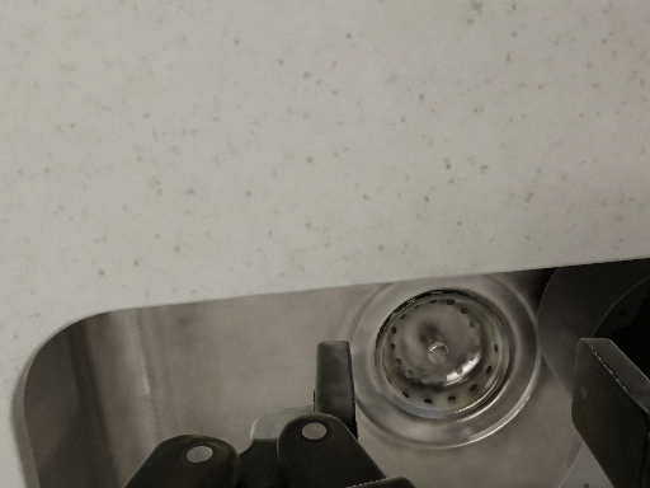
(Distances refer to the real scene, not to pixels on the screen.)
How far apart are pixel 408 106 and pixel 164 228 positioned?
3.58 inches

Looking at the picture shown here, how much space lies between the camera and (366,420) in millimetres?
439

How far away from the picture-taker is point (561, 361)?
379mm

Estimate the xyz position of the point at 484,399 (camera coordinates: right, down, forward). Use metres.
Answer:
(0.097, 0.095, 0.446)

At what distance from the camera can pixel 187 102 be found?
235 millimetres

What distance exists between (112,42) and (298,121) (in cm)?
6.3

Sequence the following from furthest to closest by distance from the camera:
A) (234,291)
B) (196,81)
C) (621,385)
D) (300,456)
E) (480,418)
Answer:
(480,418) → (234,291) → (196,81) → (621,385) → (300,456)

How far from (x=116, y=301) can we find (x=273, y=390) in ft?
0.637

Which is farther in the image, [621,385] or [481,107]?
[481,107]

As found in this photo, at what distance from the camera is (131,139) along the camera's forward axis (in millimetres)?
237

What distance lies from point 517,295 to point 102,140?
0.887 ft

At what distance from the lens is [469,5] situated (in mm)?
232

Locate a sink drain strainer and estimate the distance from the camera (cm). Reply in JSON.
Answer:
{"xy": [442, 331], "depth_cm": 46.2}

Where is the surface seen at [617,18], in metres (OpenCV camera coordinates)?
(0.095, -0.073, 0.236)

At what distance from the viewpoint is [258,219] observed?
0.247 m

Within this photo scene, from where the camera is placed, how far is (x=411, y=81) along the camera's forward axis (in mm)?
238

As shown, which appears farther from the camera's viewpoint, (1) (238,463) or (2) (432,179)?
(2) (432,179)

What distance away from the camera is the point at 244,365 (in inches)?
16.67
